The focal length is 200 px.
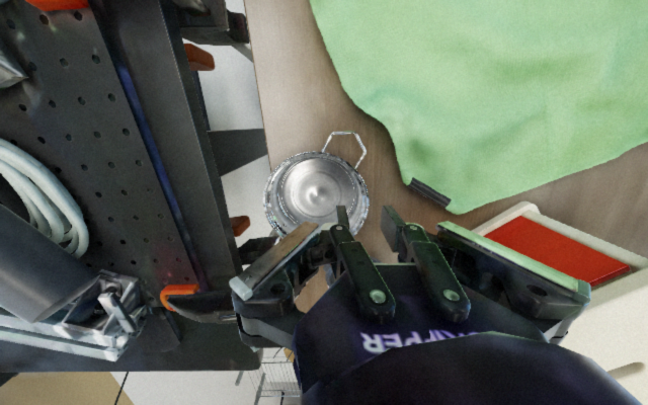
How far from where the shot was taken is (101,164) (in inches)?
6.92

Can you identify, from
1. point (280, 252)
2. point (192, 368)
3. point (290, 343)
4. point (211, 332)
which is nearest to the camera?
point (290, 343)

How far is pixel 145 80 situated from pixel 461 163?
0.923ft

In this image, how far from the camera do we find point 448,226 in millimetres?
117

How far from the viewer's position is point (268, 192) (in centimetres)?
19.3

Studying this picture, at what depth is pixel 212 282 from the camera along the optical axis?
0.235 meters

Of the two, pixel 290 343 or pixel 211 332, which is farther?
pixel 211 332

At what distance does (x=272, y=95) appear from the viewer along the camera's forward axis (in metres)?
0.186

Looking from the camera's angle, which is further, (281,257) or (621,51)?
(621,51)

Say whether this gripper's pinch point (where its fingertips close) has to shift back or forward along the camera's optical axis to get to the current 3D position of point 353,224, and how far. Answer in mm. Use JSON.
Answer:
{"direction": "forward", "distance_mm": 34}

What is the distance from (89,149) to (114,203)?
49 millimetres

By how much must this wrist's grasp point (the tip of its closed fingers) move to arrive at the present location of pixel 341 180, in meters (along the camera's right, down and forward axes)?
(-0.014, -0.034, 0.041)

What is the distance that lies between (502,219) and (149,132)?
0.350 m

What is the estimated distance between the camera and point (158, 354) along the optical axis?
285 millimetres

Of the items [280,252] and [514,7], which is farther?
[514,7]

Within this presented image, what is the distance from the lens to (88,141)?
0.169 meters

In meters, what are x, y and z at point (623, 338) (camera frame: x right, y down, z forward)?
(0.195, 0.089, 0.132)

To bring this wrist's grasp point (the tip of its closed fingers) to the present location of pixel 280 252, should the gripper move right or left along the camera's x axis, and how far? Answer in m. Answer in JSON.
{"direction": "left", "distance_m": 0.052}

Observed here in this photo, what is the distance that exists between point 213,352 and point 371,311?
1.056 ft

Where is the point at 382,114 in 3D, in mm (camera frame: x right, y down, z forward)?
(49, -74, 170)

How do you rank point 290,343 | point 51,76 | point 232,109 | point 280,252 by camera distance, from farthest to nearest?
point 232,109 > point 51,76 > point 280,252 > point 290,343

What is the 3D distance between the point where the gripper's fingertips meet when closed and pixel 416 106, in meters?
0.103

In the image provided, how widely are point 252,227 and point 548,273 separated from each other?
3.546 feet

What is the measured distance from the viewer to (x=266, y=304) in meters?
0.074

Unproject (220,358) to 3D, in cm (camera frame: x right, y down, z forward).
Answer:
(-14.6, 22.0, 28.4)

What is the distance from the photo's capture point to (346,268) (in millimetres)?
88

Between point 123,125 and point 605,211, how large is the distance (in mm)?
472
